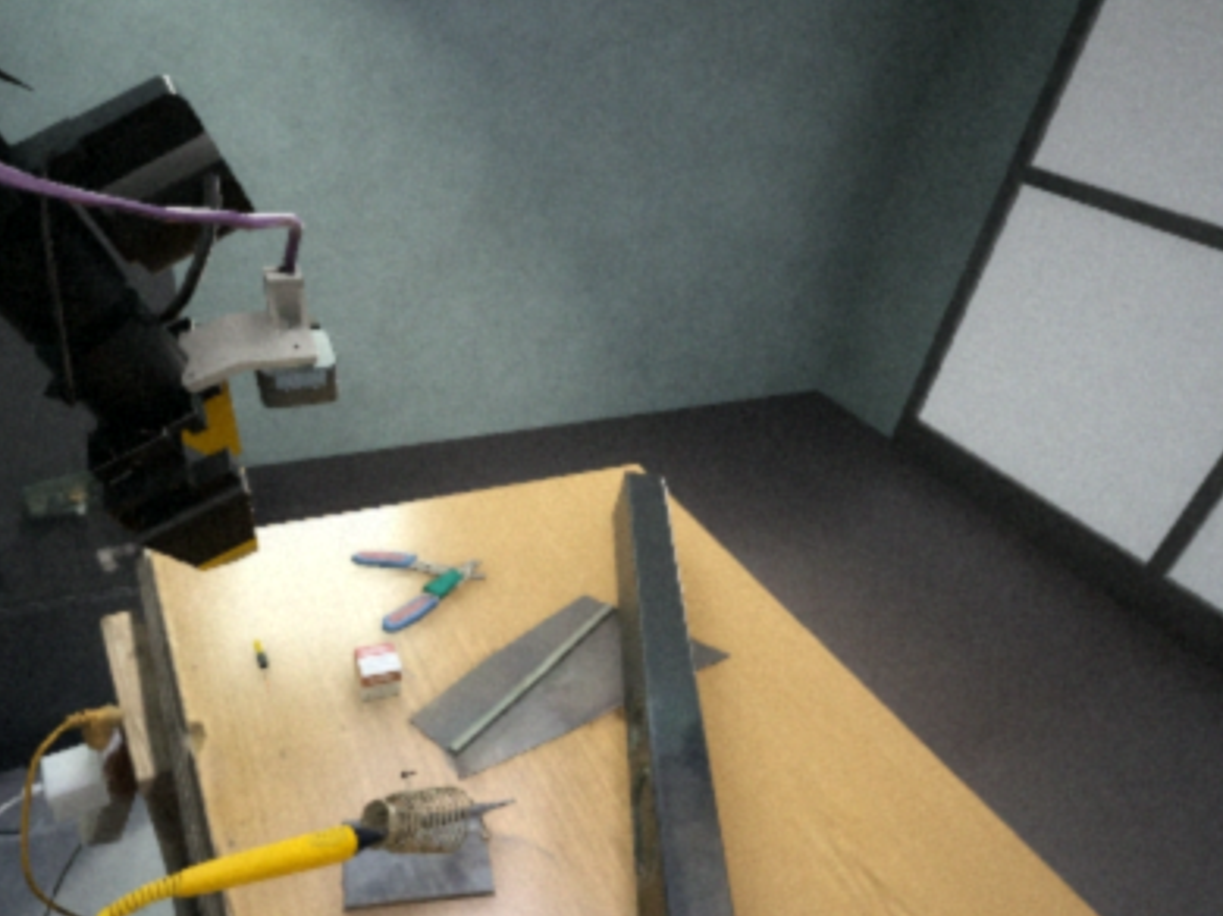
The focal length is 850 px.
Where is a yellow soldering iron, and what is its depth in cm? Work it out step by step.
Location: (290, 857)
Endpoints: (182, 884), (388, 832)
Size in pixels = √((388 - 182)² + (884 - 832)²) = 212 px
Real size ≈ 13.4 cm
Distance = focal length × real size / size in pixels = 850 × 13.4 / 212 = 53.7 cm
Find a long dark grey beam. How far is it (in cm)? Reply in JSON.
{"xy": [678, 905], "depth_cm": 56.6}
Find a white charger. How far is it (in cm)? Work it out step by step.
Location: (61, 770)
Endpoints: (57, 753), (78, 815)
Size in pixels = √((78 - 57)² + (815 - 753)²) = 65 px
Real size ≈ 5.9 cm
Distance = focal length × real size / size in pixels = 850 × 5.9 / 65 = 77.2 cm
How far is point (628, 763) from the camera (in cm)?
73.5
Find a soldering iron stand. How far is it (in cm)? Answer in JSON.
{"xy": [456, 873], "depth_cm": 62.7}
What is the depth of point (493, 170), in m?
2.297
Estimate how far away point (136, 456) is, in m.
0.419
